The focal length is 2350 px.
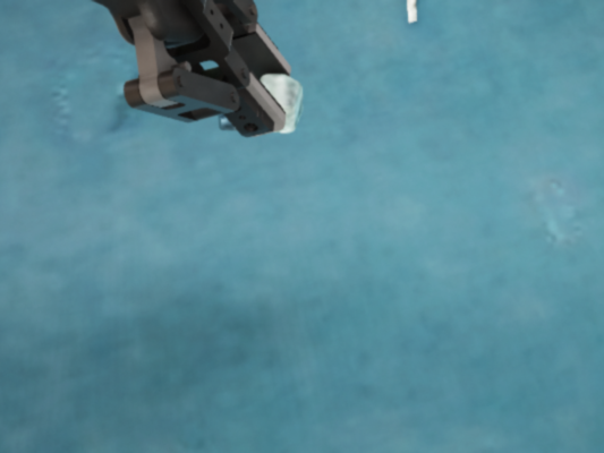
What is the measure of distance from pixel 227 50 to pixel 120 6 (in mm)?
62

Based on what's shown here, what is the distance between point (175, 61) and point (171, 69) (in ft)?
0.06

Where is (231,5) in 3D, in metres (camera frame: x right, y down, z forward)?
(-0.031, -0.099, 1.054)

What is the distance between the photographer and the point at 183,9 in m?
1.01

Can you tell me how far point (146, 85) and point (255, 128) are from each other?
95 mm

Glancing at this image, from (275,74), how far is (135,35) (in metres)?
0.11

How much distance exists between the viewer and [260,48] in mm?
1076

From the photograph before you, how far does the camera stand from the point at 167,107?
1.01 meters

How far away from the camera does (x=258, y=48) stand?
107.6cm

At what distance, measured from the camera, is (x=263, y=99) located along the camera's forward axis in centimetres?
106.2

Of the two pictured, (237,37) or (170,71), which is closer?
(170,71)

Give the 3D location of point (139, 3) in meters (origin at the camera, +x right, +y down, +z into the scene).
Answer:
(-0.068, -0.093, 0.983)

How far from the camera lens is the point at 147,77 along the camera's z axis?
99.1 cm

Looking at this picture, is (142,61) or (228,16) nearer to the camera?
(142,61)

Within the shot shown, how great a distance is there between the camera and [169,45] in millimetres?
1019

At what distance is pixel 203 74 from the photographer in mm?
1049

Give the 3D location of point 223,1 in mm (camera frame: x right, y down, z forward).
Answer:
(-35, -101, 1052)

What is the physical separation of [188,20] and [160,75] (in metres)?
0.04

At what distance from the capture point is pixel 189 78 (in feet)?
3.27

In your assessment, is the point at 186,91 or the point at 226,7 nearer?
the point at 186,91
